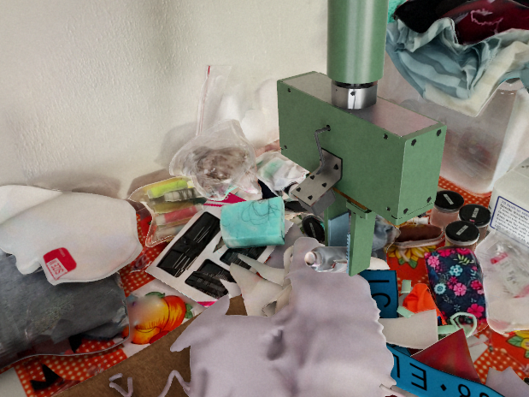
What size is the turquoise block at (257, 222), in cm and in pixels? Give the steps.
True span: about 8.3 cm
Endpoints: (220, 225), (284, 220)
Apparent span = sqrt((284 - 220)^2 + (225 - 220)^2) = 64 px
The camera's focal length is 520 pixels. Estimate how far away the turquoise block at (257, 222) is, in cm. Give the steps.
Distance = focal length * true span / apparent span = 520 * 8.3 / 64 = 67.4 cm
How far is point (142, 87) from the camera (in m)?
0.67
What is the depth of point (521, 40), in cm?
63.0
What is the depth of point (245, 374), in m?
0.49
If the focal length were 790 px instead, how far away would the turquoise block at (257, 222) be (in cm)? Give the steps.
Distance = focal length * true span / apparent span = 790 * 8.3 / 64 = 102.5 cm
